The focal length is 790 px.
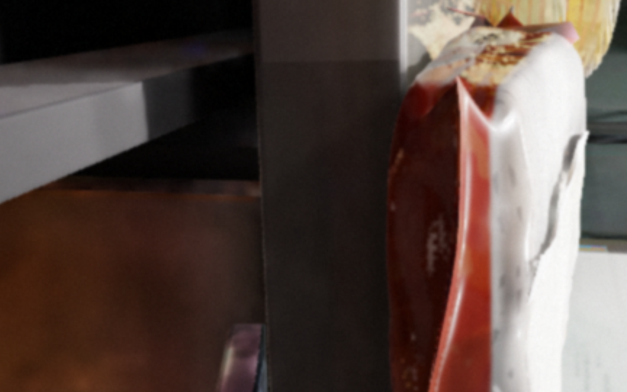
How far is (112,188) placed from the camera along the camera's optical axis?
0.249 meters

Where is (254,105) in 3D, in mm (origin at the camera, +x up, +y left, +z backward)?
(40, 26, -347)

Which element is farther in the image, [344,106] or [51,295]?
[51,295]

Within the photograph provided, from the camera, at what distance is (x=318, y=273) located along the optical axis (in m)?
0.212

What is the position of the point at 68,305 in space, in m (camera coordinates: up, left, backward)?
(-0.036, 0.079, -0.259)

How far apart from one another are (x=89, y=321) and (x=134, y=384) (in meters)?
0.025

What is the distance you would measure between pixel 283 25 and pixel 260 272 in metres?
0.078

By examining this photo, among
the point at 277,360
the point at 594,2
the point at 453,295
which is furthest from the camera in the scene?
the point at 594,2

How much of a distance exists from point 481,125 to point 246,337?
0.058 metres

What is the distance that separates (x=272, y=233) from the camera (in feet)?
0.697

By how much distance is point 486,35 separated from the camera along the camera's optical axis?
0.252 metres

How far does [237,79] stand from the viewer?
253 mm

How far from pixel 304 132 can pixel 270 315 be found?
0.172 ft

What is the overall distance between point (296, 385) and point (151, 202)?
7.1 centimetres

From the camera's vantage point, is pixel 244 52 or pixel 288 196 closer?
pixel 288 196

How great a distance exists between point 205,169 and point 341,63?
78mm

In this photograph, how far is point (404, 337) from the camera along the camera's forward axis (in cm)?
16.3

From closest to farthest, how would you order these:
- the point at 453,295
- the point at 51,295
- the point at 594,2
the point at 453,295
the point at 51,295
the point at 594,2

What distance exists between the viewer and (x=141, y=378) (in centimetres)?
25.9

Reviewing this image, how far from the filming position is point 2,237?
0.849ft

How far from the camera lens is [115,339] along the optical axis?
0.846 ft

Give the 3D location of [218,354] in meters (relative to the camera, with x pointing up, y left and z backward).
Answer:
(-0.050, 0.030, -0.250)

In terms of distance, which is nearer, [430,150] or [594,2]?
[430,150]
